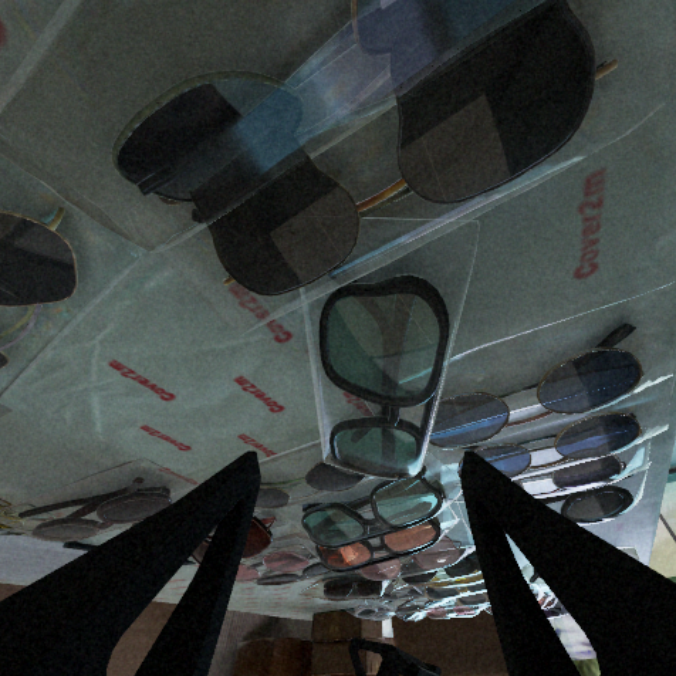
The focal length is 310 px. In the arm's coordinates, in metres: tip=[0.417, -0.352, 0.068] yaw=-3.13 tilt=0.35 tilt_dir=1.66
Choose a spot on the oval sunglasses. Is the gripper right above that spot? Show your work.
Oval sunglasses: at (100, 514)
Going straight down, the gripper lands at: (359, 378)
Gap right in the image ~ -0.221 m
Gap up in the image ~ -0.178 m
Image right, in the arm's axes = (cos(yaw), sin(yaw)) = (cos(-3.13), sin(-3.13)) = (-1.000, -0.012)
Image up, in the arm's axes = (-sin(yaw), cos(yaw)) = (0.012, -1.000)
Move = gap right * image right + gap up * image up = -0.221 * (-1.000, -0.012) + (-0.178) * (0.012, -1.000) = (0.219, 0.181) m
Goal = tip + move = (0.417, -0.352) + (0.219, 0.181) = (0.636, -0.171) m
Length of the move = sqrt(0.219**2 + 0.181**2) = 0.284 m
Lined up (within 0.02 m)? 0.284 >= 0.02, so no
